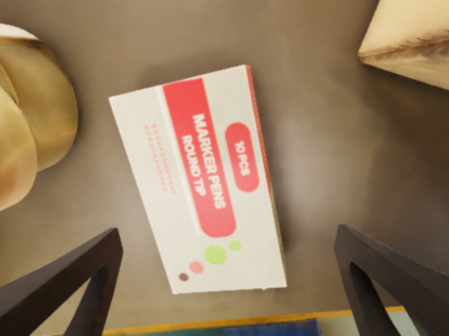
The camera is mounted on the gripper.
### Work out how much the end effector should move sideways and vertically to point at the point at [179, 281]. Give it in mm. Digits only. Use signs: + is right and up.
(-31, -79)

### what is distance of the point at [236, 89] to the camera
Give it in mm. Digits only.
145

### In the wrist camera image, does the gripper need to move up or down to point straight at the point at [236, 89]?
up

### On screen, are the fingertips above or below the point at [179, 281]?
above

